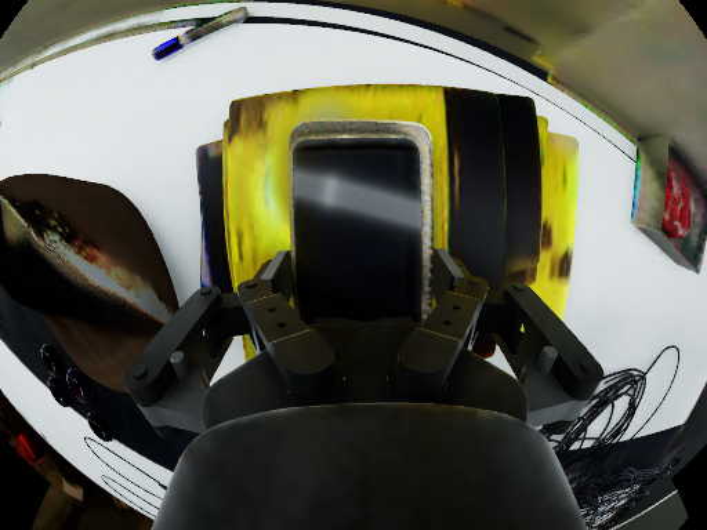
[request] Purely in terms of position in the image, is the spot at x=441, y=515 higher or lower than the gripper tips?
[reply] Lower.
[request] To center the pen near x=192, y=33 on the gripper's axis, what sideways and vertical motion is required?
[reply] Left by 14 centimetres, up by 18 centimetres.
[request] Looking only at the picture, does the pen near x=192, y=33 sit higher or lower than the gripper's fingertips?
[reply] Higher.
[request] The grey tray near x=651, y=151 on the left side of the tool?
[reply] No.
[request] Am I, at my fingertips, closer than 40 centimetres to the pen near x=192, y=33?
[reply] Yes.
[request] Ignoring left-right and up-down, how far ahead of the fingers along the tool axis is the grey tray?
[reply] Approximately 5 centimetres.
